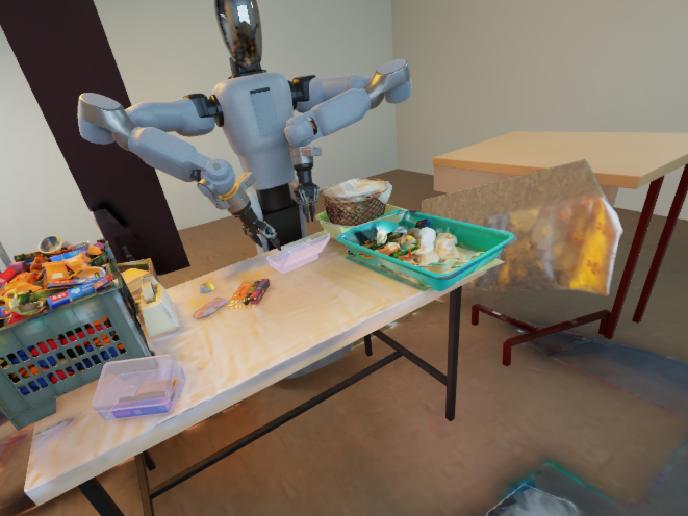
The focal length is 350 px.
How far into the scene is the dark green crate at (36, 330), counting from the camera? 630 millimetres
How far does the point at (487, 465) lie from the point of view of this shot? 1238 millimetres
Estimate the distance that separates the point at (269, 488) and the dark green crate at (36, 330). 945 millimetres
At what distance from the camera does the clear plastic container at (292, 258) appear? 1105 millimetres
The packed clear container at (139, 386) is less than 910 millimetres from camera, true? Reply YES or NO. YES
